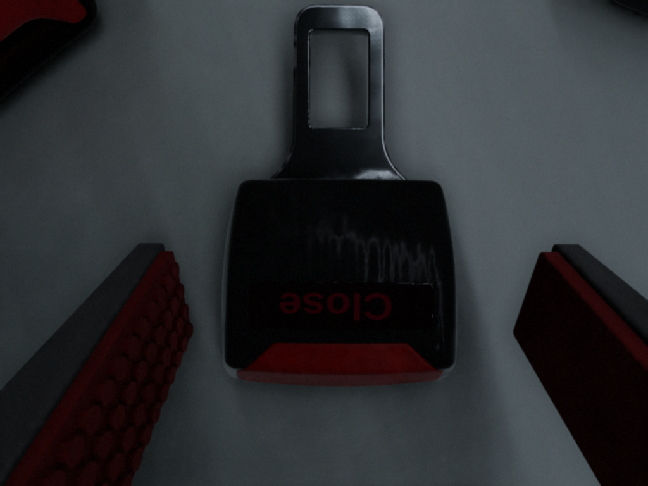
- Hey, which is nearer the camera, the spot at (300, 408) or the spot at (165, 299)?
- the spot at (165, 299)
- Tell me how far into the scene the black seat belt extender located at (335, 305) sits, measured from the camera.
- 0.076 m
- How far back from the lens is the spot at (520, 3)?
- 0.106 m
- I need to know if the spot at (342, 285) is closer than 0.03 m to the camera. (Y/N)
- N
- Of the spot at (321, 77) and the spot at (578, 245), which has the smaller depth?
- the spot at (578, 245)
- Along the viewing direction, how far away is the spot at (60, 164)?
- 0.105 m
- how far away is the spot at (578, 245) from the black seat belt extender located at (335, 305)
- 0.047 m
